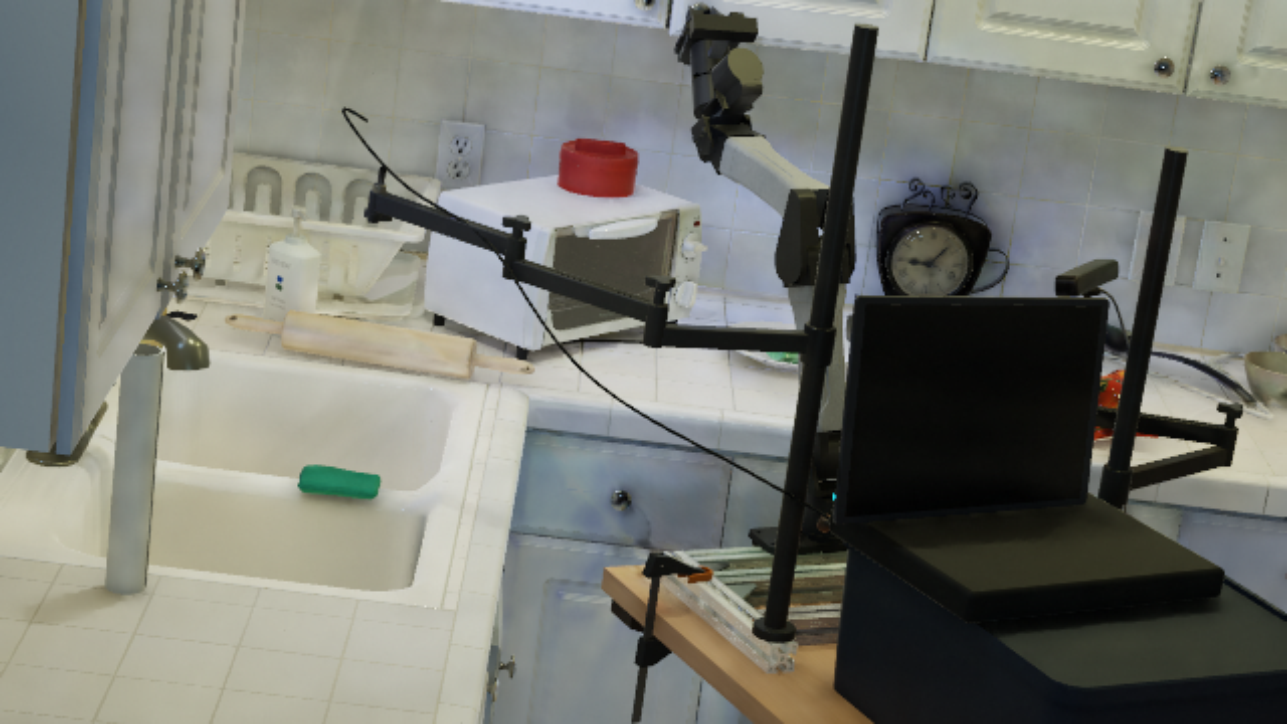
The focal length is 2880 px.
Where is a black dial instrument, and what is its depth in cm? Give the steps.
Location: (903, 260)
Edge pixels: (876, 236), (990, 236)
Size in pixels = 990 - 876 = 114 px
True size ≈ 18.1 cm
Depth = focal length × true size / size in pixels = 2880 × 18.1 / 114 = 457.3 cm
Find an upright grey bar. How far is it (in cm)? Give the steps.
Location: (133, 576)
Edge pixels: (124, 595), (144, 344)
Size in pixels = √((144 - 124)² + (595 - 344)²) = 252 px
True size ≈ 28.1 cm
Depth = focal length × true size / size in pixels = 2880 × 28.1 / 252 = 321.1 cm
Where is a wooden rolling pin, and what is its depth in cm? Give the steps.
Location: (373, 348)
Edge pixels: (225, 318), (534, 369)
Size in pixels = √((534 - 225)² + (369 - 318)²) = 313 px
True size ≈ 44.8 cm
Depth = focal length × true size / size in pixels = 2880 × 44.8 / 313 = 412.2 cm
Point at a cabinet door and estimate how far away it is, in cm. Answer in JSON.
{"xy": [131, 246], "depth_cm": 236.6}
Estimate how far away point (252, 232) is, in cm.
427.4
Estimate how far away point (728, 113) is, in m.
3.97
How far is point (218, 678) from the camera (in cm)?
300.9
